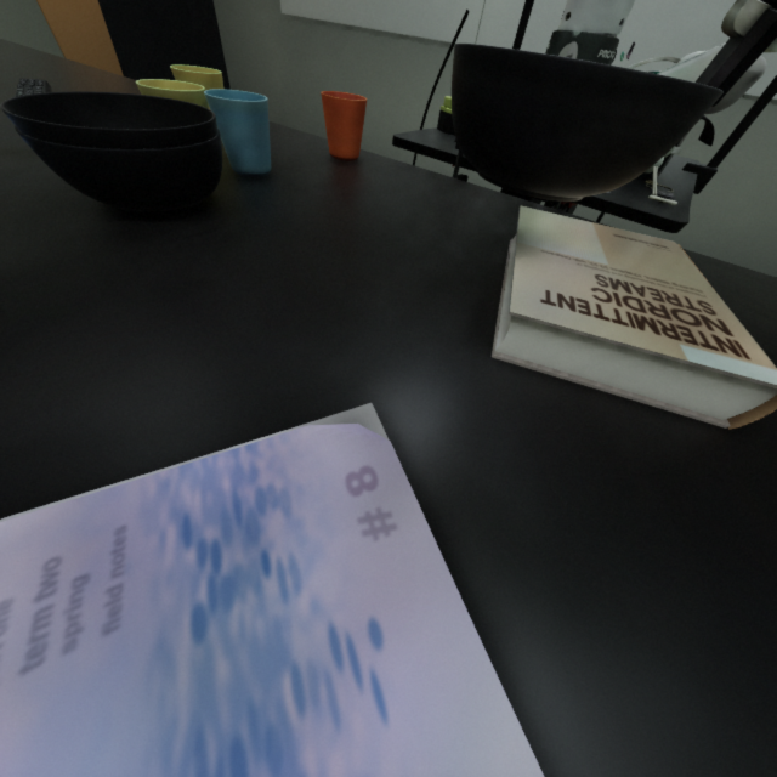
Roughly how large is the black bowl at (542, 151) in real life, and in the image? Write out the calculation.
Real size ≈ 14.0 cm
Edge pixels: (451, 110), (672, 147)
Apparent size = √((672 − 451)² + (147 − 110)²) = 224 px
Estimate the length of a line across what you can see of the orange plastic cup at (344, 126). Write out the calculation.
Real size ≈ 6.5 cm
Edge pixels: (325, 126), (363, 126)
Apparent size = 363 − 325 = 38 px
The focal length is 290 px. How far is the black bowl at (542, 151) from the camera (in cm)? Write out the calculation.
Depth = focal length × real size / apparent size = 290 × 14.0 / 224 = 18.1 cm
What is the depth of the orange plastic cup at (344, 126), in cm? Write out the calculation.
Depth = focal length × real size / apparent size = 290 × 6.5 / 38 = 49.6 cm
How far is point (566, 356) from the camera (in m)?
0.220
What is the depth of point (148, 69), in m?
1.077
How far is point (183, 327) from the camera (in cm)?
21.7
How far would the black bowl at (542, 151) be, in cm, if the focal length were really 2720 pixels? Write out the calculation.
Depth = focal length × real size / apparent size = 2720 × 14.0 / 224 = 170.0 cm
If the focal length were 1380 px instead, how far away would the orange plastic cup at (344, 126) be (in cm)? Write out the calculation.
Depth = focal length × real size / apparent size = 1380 × 6.5 / 38 = 236.1 cm
